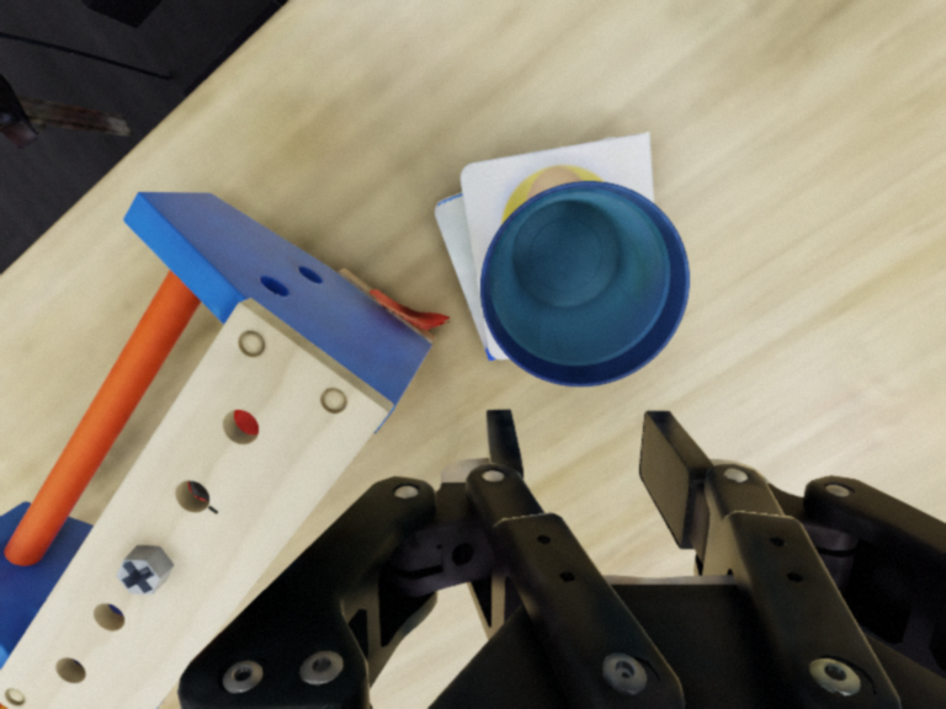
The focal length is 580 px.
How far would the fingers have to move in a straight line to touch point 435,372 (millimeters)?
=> Distance is 181 mm.
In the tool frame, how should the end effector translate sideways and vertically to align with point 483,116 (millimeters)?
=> Go 24 mm left and 103 mm up.
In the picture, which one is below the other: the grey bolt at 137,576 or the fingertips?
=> The grey bolt at 137,576 appears below the fingertips in the picture.
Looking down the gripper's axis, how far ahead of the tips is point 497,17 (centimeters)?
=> 17.0 cm ahead.
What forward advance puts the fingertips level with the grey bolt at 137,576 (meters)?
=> 0.056 m forward.
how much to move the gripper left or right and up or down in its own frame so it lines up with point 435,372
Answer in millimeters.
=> You'd move 52 mm left and 38 mm down.
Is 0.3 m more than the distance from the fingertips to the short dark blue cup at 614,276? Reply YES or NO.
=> YES
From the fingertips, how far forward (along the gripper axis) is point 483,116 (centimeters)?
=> 17.0 cm more.
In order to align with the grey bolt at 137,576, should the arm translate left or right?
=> Looks like left.
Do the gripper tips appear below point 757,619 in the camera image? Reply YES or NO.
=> NO.
